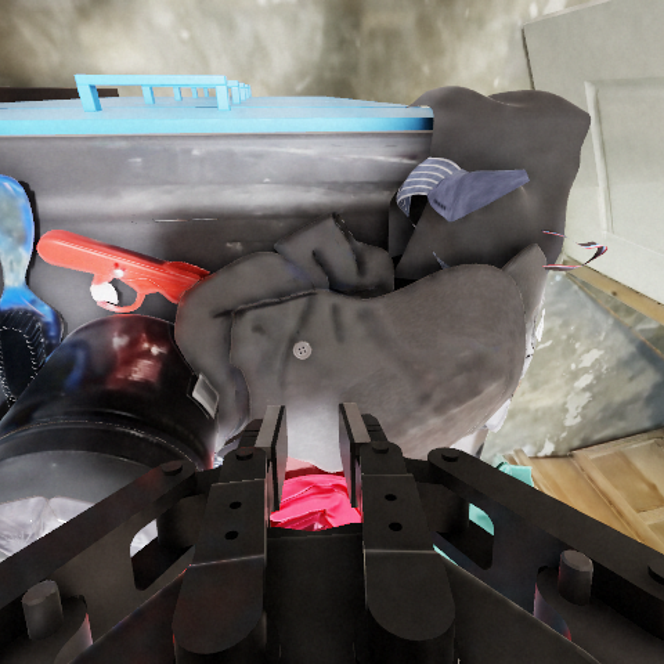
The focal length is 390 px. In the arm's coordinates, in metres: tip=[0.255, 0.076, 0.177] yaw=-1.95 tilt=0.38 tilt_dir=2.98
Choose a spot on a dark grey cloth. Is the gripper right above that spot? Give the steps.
Dark grey cloth: at (411, 365)
Where the gripper would land: (293, 304)
Error right in the image ~ 0.071 m
Error up in the image ~ -0.036 m
Image right, in the arm's axes = (cos(yaw), sin(yaw)) = (cos(-1.95), sin(-1.95)) = (-0.370, -0.929)
Image up, in the arm's axes = (-sin(yaw), cos(yaw)) = (0.929, -0.370)
Move = error right * image right + error up * image up = 0.071 * (-0.370, -0.929) + (-0.036) * (0.929, -0.370) = (-0.060, -0.053) m
Target = tip + move = (0.255, 0.076) + (-0.060, -0.053) = (0.195, 0.023) m
Length of the move = sqrt((-0.060)**2 + (-0.053)**2) = 0.080 m
Lined up (within 0.02 m)? 0.080 >= 0.02, so no
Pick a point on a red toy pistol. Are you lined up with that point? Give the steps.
Red toy pistol: at (68, 244)
Where the gripper would land: (293, 304)
Error right in the image ~ -0.130 m
Error up in the image ~ 0.037 m
Image right, in the arm's axes = (cos(yaw), sin(yaw)) = (cos(-1.95), sin(-1.95)) = (-0.370, -0.929)
Image up, in the arm's axes = (-sin(yaw), cos(yaw)) = (0.929, -0.370)
Move = error right * image right + error up * image up = -0.130 * (-0.370, -0.929) + 0.037 * (0.929, -0.370) = (0.082, 0.107) m
Target = tip + move = (0.255, 0.076) + (0.082, 0.107) = (0.337, 0.183) m
Length of the move = sqrt(0.082**2 + 0.107**2) = 0.135 m
Lined up (within 0.02 m)? 0.135 >= 0.02, so no
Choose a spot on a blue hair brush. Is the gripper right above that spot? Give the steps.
Blue hair brush: at (7, 201)
Where the gripper would land: (293, 304)
Error right in the image ~ -0.152 m
Error up in the image ~ 0.063 m
Image right, in the arm's axes = (cos(yaw), sin(yaw)) = (cos(-1.95), sin(-1.95)) = (-0.370, -0.929)
Image up, in the arm's axes = (-sin(yaw), cos(yaw)) = (0.929, -0.370)
Move = error right * image right + error up * image up = -0.152 * (-0.370, -0.929) + 0.063 * (0.929, -0.370) = (0.115, 0.118) m
Target = tip + move = (0.255, 0.076) + (0.115, 0.118) = (0.370, 0.194) m
Length of the move = sqrt(0.115**2 + 0.118**2) = 0.165 m
Lined up (within 0.02 m)? 0.165 >= 0.02, so no
